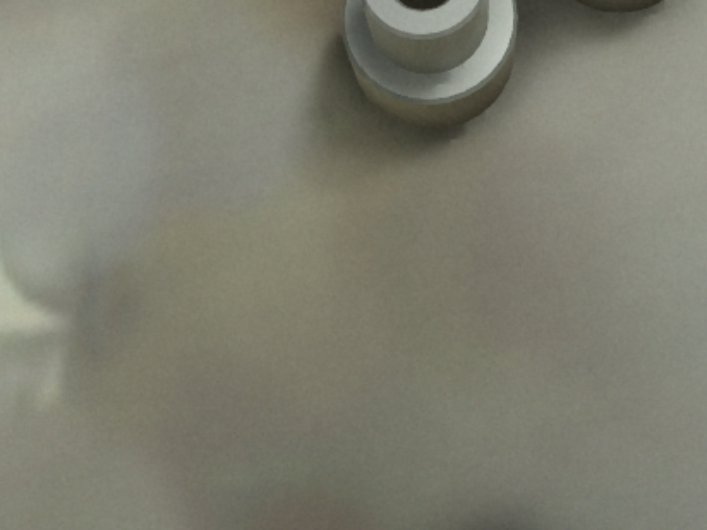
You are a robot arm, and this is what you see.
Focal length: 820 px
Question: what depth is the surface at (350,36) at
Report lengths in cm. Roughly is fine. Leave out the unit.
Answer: 14

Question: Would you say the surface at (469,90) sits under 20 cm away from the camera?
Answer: yep

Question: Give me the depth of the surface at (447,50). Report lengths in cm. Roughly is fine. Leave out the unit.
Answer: 13

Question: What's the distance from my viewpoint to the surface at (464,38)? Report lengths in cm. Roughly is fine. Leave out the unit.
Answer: 13

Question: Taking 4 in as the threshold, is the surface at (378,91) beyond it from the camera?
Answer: yep

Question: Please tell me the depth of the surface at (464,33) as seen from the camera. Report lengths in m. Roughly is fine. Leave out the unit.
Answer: 0.13

